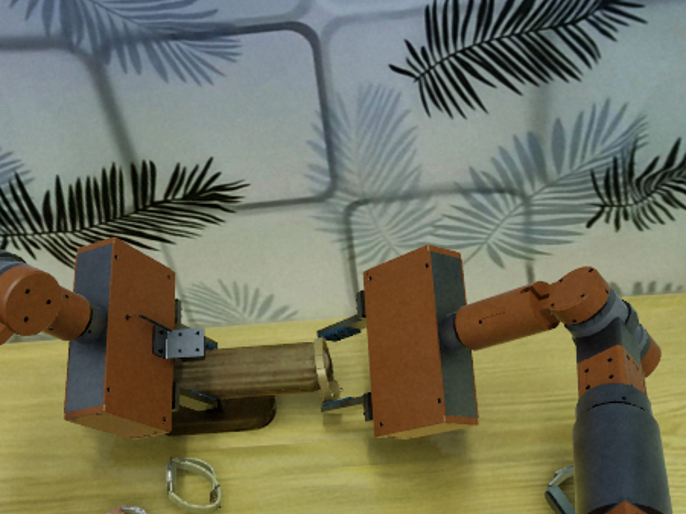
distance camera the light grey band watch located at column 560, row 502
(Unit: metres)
0.784 metres

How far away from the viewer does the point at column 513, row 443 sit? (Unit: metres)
0.854 metres

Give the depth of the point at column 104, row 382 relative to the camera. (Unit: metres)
0.708 metres

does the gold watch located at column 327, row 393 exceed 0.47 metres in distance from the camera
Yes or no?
yes

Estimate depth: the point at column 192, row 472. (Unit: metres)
0.866 metres

